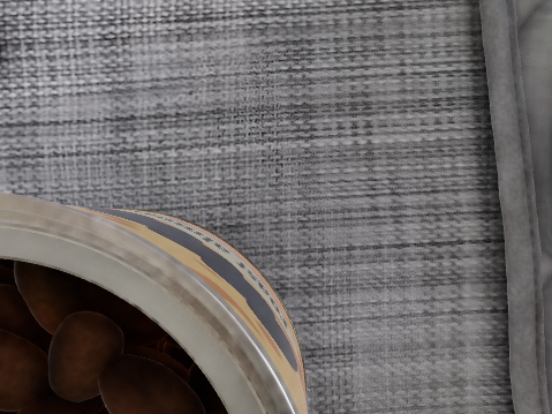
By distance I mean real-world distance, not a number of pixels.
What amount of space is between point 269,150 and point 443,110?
0.055 m

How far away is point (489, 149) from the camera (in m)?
0.163

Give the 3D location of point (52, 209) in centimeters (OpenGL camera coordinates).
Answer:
(-2.6, 0.0, -6.2)

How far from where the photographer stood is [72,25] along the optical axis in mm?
169

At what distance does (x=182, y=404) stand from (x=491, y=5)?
0.139 metres

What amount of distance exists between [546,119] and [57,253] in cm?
14.1

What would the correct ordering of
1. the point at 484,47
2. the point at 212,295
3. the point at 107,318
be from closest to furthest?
the point at 212,295
the point at 107,318
the point at 484,47

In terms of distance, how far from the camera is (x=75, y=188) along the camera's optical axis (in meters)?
0.167

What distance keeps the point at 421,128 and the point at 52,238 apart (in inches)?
4.93

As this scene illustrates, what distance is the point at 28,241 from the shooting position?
6.5 centimetres

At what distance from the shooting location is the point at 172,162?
0.166m

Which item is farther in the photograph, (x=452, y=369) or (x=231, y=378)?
(x=452, y=369)

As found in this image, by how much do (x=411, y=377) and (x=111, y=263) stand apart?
0.406ft

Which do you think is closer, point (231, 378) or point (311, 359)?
point (231, 378)

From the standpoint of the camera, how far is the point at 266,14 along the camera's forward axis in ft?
0.548

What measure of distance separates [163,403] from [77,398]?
0.018 m

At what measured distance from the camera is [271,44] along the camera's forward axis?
0.547ft

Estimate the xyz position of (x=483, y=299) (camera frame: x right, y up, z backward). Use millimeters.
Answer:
(64, -28, -162)

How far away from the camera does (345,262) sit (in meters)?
0.164

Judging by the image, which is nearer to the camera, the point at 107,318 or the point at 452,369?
the point at 107,318

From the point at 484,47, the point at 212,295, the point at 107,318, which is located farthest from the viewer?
the point at 484,47

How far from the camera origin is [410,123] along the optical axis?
164mm

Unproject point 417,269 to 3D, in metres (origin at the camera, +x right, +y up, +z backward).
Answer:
(0.044, -0.019, -0.163)
